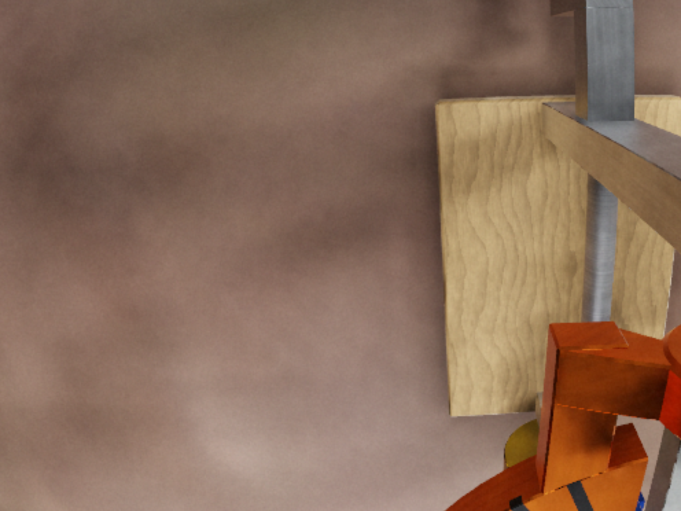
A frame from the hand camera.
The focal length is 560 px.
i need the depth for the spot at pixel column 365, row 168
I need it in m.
0.25 metres
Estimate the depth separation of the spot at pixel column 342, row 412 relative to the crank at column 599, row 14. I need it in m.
0.16 metres
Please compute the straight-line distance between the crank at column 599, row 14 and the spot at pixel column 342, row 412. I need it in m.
0.24 metres
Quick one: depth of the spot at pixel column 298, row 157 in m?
0.26 metres
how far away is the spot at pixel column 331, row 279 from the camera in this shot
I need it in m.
0.28 metres
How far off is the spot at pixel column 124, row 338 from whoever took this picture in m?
0.31 metres
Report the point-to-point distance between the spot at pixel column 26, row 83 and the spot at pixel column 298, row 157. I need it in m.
0.16 metres
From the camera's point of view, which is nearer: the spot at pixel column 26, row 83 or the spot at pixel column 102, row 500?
the spot at pixel column 26, row 83
